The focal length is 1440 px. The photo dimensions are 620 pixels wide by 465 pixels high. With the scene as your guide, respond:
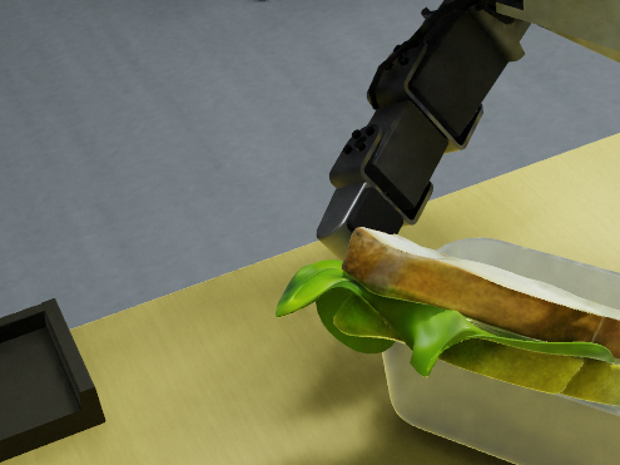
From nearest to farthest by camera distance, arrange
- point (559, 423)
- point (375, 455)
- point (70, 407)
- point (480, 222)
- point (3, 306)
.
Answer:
point (559, 423), point (375, 455), point (70, 407), point (480, 222), point (3, 306)

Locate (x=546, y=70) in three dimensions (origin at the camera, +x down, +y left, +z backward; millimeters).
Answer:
(-269, -394, -2378)

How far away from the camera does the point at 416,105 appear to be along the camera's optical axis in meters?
0.582

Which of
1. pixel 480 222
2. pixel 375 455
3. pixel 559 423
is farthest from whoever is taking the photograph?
pixel 480 222

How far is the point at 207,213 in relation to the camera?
2.175 meters

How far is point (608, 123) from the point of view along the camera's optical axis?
2.206 meters

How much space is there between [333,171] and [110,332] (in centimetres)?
15.1

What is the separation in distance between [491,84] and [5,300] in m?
1.558

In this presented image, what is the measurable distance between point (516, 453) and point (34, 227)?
1.763 meters

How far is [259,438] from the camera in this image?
584 mm

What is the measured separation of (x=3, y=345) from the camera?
64.9 centimetres

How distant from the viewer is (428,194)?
0.582 m

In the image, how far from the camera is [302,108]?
2.405m

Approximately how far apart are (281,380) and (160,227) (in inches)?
61.70

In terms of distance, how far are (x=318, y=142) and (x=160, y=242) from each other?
13.05 inches

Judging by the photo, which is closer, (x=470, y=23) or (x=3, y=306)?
(x=470, y=23)

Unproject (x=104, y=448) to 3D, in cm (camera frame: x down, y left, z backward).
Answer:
(8.9, 8.4, -59.5)

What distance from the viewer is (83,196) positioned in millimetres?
2279

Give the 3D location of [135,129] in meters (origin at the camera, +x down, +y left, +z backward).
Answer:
(-0.174, 0.294, -2.437)

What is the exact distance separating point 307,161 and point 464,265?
1.799 m

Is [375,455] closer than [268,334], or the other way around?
[375,455]

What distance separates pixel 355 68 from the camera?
249.7cm

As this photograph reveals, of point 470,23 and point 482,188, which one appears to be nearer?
point 470,23
